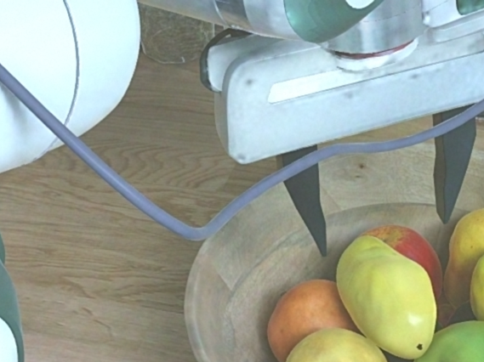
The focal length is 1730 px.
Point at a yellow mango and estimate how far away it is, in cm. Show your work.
Position in the image: (396, 294)
Edges: (364, 334), (411, 260)
Apparent size = √((411 - 364)² + (334 - 260)²) = 88 px
Physical size ≈ 6.2 cm
Distance = focal length × physical size / apparent size = 1730 × 6.2 / 88 = 121.9 cm
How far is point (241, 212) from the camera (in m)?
1.321
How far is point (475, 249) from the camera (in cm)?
127.8
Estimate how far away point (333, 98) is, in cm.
107.2
